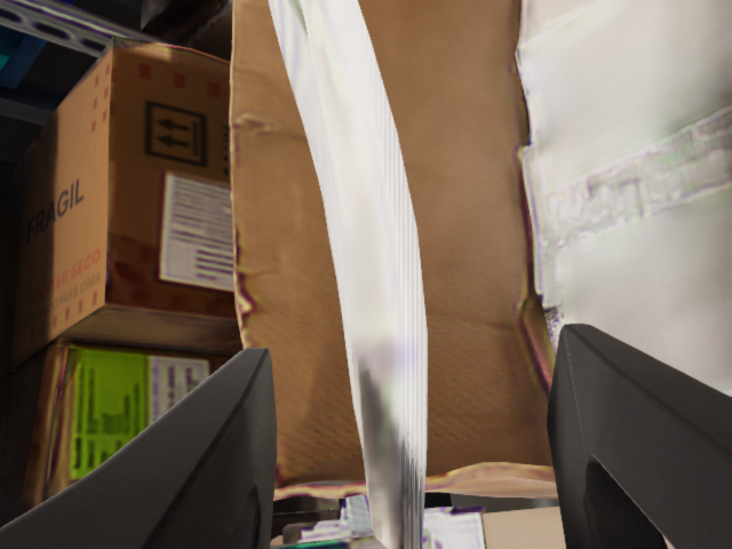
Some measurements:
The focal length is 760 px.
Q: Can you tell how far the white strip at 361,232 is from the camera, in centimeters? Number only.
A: 8.8
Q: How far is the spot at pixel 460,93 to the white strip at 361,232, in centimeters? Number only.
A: 50.6
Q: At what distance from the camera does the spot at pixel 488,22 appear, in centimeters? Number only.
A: 60.7
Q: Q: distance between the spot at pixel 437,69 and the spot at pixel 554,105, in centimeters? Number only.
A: 9.6
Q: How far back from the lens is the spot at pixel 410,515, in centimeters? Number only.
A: 7.0
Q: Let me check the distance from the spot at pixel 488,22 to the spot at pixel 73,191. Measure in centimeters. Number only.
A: 36.7
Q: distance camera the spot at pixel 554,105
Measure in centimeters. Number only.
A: 58.1
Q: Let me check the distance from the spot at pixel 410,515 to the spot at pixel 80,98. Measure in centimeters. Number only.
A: 66.0
